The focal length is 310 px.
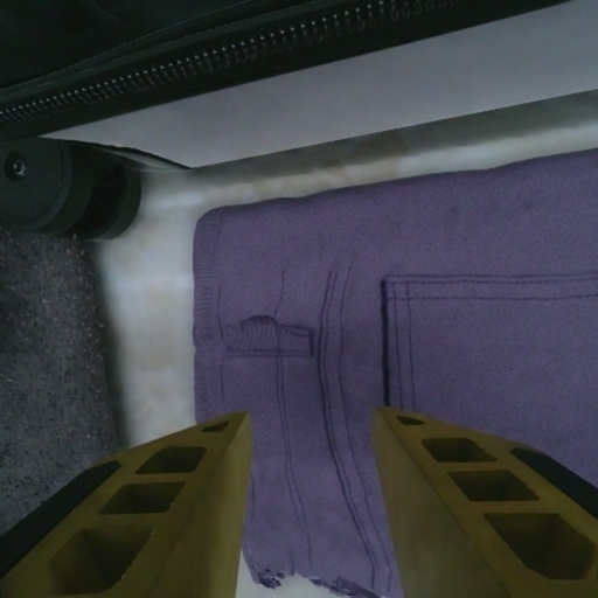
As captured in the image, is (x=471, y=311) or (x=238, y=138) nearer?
(x=238, y=138)

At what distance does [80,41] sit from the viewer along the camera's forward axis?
110 millimetres

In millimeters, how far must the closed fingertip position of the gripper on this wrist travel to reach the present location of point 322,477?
95

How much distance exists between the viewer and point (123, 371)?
194 mm

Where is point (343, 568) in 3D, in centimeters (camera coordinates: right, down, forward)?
(2.5, 14.8, 17.3)

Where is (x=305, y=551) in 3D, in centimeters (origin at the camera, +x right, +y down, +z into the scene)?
(0.4, 14.2, 17.6)

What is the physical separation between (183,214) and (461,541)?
0.173 meters

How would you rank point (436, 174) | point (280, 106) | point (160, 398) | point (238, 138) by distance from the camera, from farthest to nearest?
point (160, 398)
point (436, 174)
point (238, 138)
point (280, 106)

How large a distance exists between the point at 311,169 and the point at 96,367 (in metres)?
0.157

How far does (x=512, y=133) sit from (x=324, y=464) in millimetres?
179

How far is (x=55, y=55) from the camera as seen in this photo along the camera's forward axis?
4.11 inches

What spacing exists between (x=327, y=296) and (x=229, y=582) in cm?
11.0

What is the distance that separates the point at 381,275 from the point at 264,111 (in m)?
0.086

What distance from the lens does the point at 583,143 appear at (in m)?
0.130

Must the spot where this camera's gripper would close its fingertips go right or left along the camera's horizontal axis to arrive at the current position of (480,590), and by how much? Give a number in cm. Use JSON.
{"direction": "right", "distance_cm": 1.8}

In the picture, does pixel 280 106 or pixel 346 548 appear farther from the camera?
pixel 346 548

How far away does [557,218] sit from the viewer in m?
0.128

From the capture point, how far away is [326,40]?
5.5 centimetres

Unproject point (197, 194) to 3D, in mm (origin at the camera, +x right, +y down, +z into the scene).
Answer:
(-54, -56, 168)

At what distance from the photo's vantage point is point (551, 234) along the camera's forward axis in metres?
0.130

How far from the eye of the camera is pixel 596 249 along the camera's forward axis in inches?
5.02

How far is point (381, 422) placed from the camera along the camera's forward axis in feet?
0.267

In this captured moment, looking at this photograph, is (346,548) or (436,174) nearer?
(436,174)

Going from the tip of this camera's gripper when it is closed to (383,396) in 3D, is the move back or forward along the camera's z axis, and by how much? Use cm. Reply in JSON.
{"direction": "forward", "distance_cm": 6.1}

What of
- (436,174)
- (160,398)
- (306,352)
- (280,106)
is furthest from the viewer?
(160,398)

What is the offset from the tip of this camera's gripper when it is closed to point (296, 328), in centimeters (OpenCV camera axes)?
(-0.6, -2.1, 6.6)

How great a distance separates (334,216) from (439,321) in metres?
0.068
